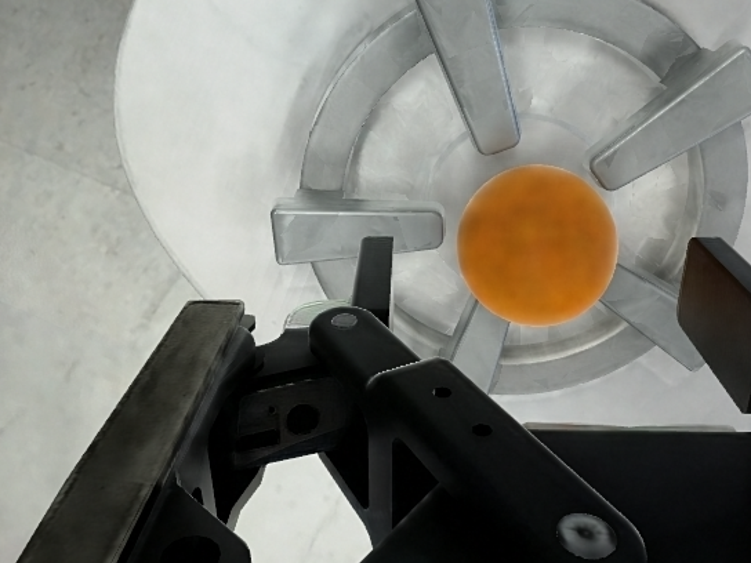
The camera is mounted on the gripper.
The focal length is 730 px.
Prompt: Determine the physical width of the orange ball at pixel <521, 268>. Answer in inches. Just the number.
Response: 1.6

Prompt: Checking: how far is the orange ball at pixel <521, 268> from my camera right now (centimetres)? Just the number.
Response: 17.5

